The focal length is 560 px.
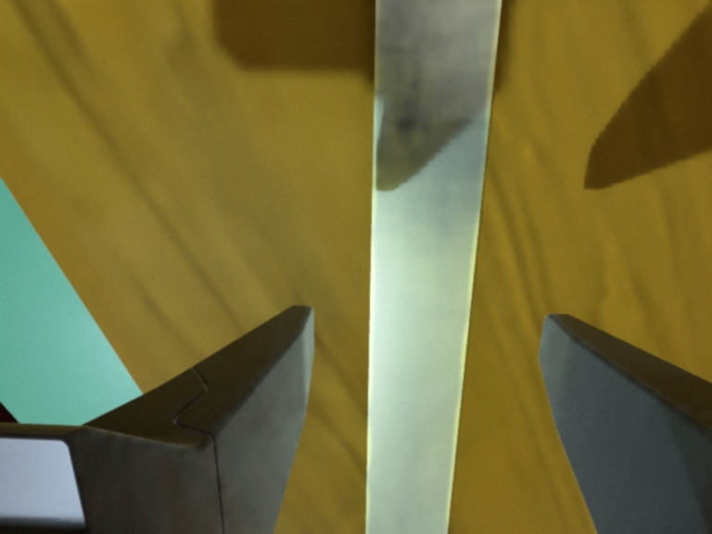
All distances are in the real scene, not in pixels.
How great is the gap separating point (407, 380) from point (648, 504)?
0.286 ft

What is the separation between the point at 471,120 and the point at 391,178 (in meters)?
0.022

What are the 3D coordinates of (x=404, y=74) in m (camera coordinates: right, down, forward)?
(0.011, -0.043, 0.123)

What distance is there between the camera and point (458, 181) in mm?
133

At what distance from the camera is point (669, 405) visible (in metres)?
0.068

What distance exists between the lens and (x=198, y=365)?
3.00 inches

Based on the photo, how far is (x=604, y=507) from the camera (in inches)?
3.26

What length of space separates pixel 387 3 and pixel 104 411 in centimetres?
52.5

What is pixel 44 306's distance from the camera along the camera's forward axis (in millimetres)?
493

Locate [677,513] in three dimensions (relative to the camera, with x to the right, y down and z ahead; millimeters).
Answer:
(38, 29, 67)

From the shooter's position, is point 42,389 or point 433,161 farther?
point 42,389

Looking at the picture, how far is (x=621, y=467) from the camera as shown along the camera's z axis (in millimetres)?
78

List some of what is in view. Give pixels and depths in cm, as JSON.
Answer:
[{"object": "ruler", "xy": [407, 243], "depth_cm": 14.0}]

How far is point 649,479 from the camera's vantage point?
0.072 meters

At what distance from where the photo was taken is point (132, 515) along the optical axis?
0.142ft

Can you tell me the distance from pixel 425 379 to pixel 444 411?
0.012 metres

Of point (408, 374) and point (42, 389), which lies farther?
point (42, 389)

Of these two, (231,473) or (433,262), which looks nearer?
(231,473)
